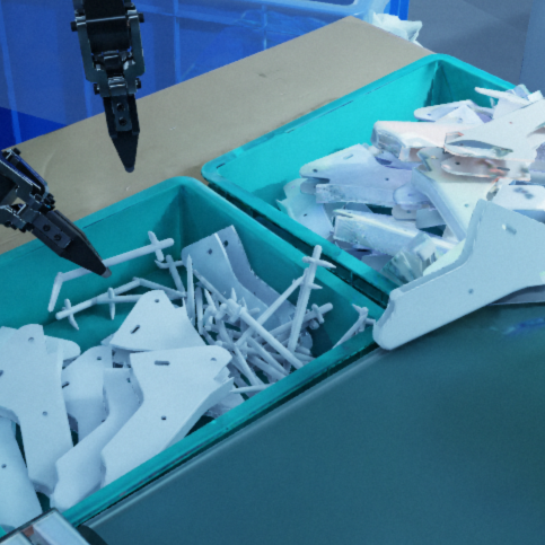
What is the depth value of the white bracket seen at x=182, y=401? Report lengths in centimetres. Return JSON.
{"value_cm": 79.1}
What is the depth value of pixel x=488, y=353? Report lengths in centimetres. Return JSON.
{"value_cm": 75.6}
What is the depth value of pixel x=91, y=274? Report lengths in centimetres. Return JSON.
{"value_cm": 95.6}
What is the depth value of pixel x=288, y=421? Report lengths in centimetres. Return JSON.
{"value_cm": 70.9}
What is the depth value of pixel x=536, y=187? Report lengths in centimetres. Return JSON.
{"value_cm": 94.6}
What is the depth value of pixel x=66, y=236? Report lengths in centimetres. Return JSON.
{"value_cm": 79.3}
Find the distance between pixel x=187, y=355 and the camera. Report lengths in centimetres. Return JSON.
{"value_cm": 82.1}
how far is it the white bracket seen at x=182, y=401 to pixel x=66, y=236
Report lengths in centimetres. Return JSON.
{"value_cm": 14.2}
